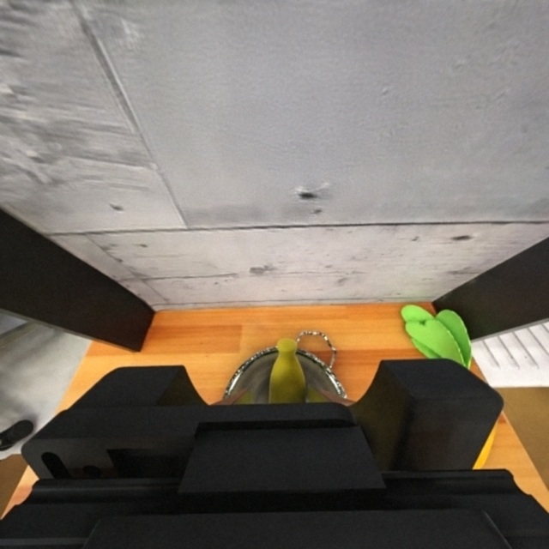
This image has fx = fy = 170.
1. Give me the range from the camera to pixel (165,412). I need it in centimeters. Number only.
3.3
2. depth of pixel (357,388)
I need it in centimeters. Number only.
16.0
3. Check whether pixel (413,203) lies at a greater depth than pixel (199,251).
no
